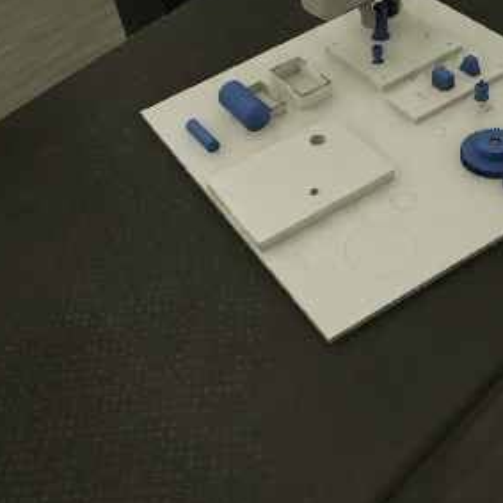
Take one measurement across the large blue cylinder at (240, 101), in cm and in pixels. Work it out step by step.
True size ≈ 6.6 cm
Edges: (224, 84), (265, 126)
Apparent size = √((265 − 224)² + (126 − 84)²) = 59 px
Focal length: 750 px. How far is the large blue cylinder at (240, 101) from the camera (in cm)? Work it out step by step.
Depth = focal length × true size ÷ apparent size = 750 × 6.6 ÷ 59 = 83.9 cm
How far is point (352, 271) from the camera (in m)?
0.639
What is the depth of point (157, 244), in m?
0.714
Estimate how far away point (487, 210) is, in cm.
66.0
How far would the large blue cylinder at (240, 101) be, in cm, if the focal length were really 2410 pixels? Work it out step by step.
Depth = focal length × true size ÷ apparent size = 2410 × 6.6 ÷ 59 = 269.6 cm
